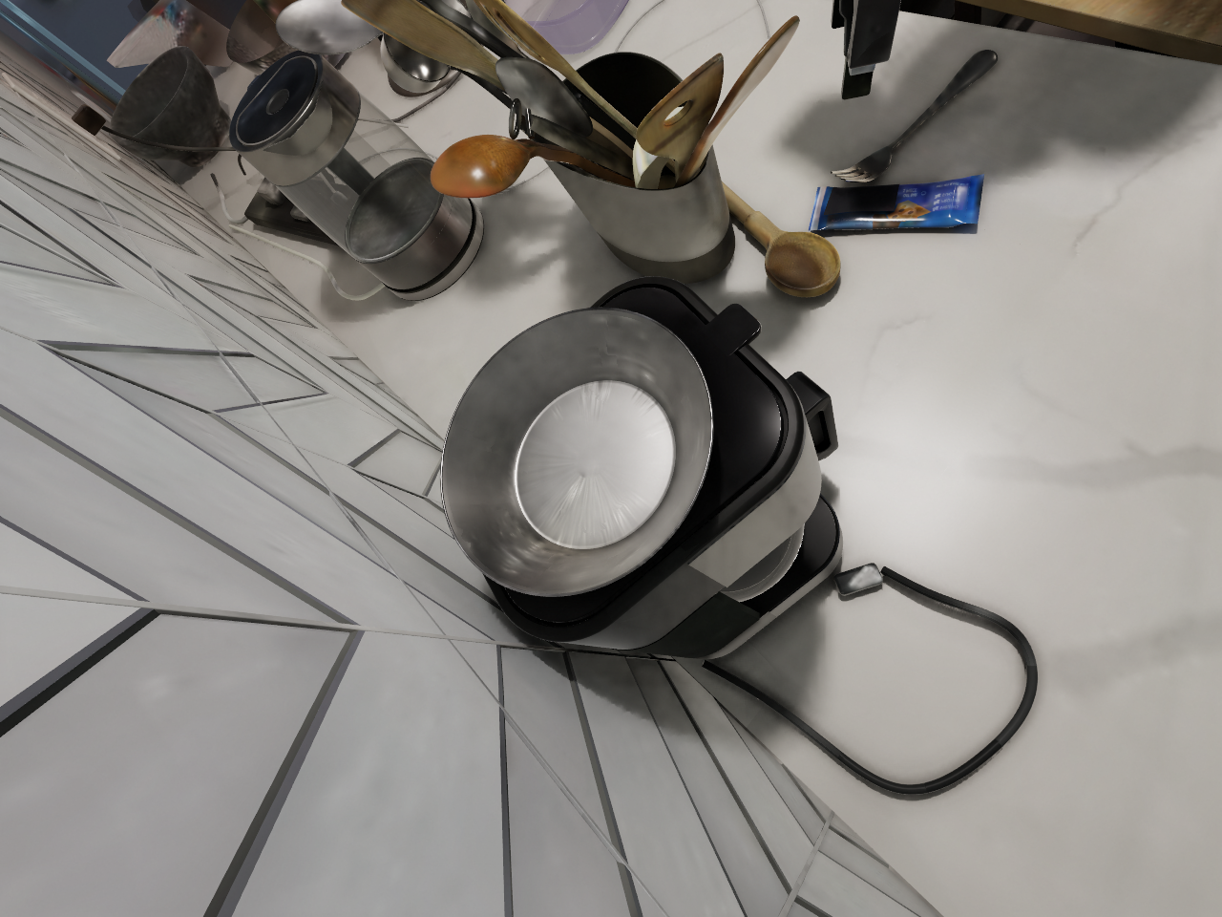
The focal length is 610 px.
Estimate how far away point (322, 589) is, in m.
0.21
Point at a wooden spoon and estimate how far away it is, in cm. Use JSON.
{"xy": [806, 259], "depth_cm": 55.9}
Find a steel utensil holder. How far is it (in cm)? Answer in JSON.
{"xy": [673, 241], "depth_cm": 54.1}
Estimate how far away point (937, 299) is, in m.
0.51
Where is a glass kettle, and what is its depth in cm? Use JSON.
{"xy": [336, 159], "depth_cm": 59.6}
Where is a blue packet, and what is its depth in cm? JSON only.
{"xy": [889, 205], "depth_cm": 53.7}
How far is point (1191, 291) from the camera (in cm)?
43.3
